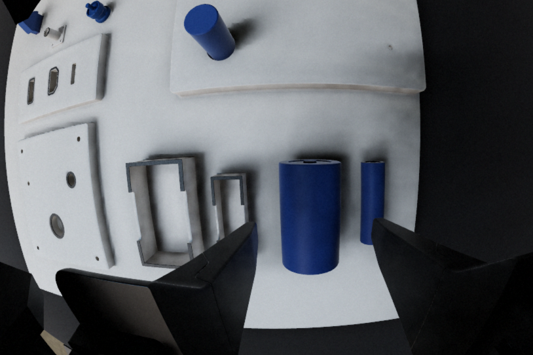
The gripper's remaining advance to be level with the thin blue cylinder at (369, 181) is 4 centimeters.
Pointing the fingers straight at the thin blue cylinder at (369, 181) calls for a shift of 3 centimeters right and 1 centimeter up.
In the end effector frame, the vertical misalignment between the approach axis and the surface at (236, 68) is 7 centimeters up.
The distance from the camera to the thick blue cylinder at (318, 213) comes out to 12 centimeters.
